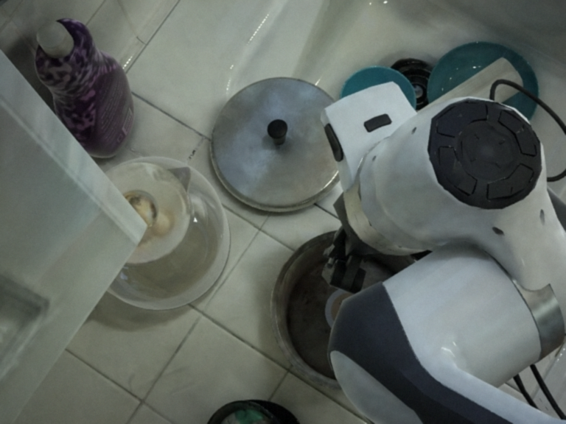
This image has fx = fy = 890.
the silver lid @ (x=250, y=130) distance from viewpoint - 97.8 cm.
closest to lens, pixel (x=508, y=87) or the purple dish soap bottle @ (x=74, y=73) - The purple dish soap bottle @ (x=74, y=73).
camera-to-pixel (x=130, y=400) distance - 93.3 cm.
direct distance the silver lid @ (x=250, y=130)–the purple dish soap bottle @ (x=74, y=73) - 22.5 cm.
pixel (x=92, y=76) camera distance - 85.9 cm.
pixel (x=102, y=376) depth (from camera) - 94.3 cm.
